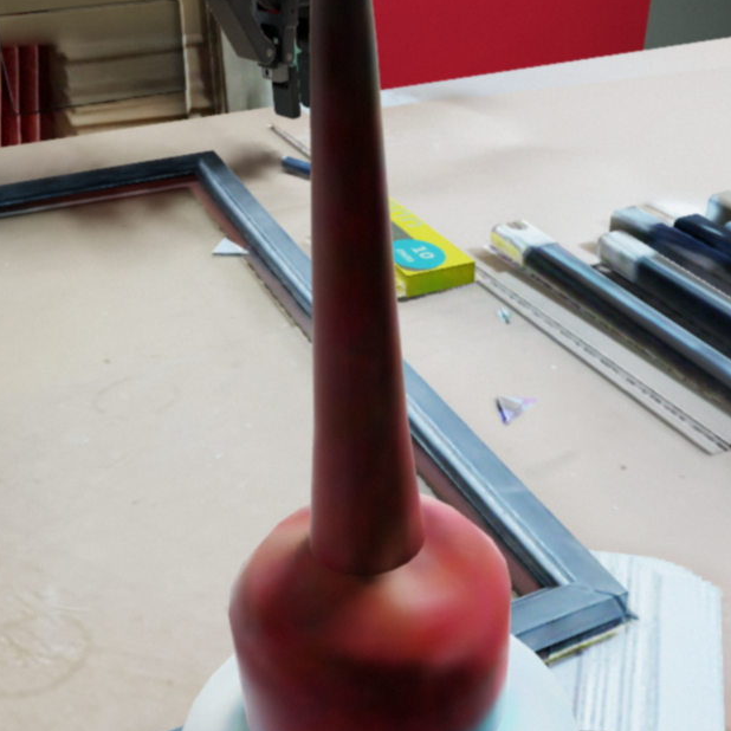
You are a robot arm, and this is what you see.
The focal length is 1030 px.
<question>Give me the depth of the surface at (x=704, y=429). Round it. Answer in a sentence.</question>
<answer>The depth is 0.47 m.</answer>
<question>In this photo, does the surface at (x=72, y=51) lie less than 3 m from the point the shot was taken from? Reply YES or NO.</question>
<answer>YES</answer>
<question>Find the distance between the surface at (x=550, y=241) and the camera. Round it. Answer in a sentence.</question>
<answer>Its depth is about 0.63 m.</answer>
